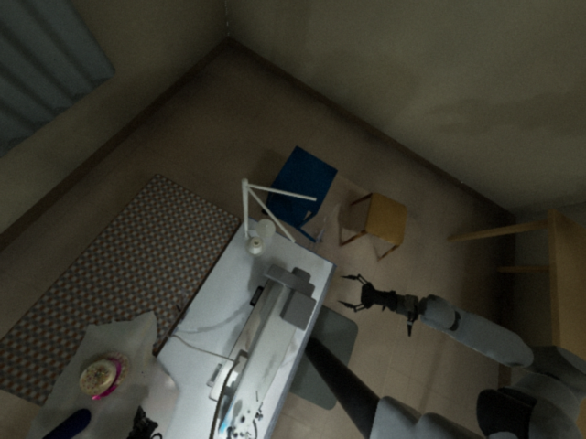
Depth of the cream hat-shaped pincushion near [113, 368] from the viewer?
61.1 centimetres

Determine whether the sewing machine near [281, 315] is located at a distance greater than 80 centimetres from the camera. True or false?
False

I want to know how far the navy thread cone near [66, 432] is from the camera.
53.2 centimetres

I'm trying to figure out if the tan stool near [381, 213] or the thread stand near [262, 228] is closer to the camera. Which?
The thread stand

